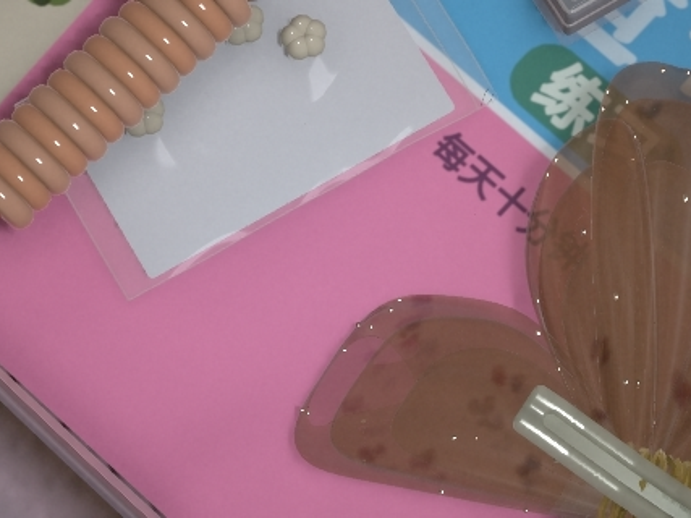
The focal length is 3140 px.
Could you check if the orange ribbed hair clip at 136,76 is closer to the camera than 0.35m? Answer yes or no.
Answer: no
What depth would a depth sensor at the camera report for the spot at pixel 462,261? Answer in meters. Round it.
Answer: approx. 0.56m
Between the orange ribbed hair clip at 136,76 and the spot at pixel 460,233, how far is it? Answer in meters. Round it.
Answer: approx. 0.06m
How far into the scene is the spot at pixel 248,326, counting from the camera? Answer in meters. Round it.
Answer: approx. 0.56m
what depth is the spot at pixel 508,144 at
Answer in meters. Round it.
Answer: approx. 0.57m
